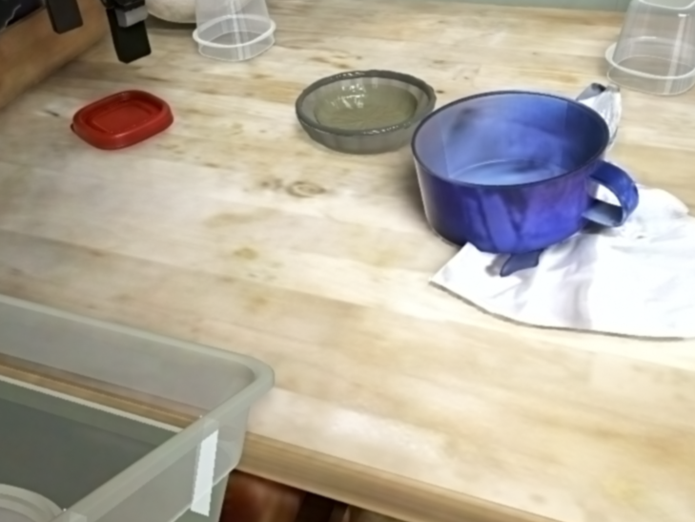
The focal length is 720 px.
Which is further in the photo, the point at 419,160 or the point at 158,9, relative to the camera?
the point at 158,9

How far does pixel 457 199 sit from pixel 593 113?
10.0 centimetres

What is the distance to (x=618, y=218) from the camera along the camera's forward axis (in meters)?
0.383

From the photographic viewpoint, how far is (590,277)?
362 millimetres

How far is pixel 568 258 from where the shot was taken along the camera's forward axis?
1.266ft

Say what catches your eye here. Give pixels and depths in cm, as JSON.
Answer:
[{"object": "clear container", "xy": [674, 22], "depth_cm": 50.2}, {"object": "blue bowl", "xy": [507, 154], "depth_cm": 46.4}, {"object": "red lid", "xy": [105, 117], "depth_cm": 55.1}, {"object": "small dish", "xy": [366, 125], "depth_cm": 51.1}, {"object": "white napkin", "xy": [677, 261], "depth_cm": 37.7}]

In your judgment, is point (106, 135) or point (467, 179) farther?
point (106, 135)

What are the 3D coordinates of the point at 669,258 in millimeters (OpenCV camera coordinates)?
(170, -2, 380)

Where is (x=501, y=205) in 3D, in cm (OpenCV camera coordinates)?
(8.0, -2.9, 37.2)

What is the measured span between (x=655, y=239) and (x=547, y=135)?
0.095 m

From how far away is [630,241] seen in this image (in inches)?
15.63

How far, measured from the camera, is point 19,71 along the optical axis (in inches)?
23.48

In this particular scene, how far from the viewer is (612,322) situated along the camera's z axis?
347 millimetres

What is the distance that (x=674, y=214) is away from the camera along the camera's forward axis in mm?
411

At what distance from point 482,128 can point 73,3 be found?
1.022 ft

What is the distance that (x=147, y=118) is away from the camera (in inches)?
21.45

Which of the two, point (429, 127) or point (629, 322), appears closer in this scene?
point (629, 322)

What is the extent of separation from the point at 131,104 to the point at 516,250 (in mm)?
335
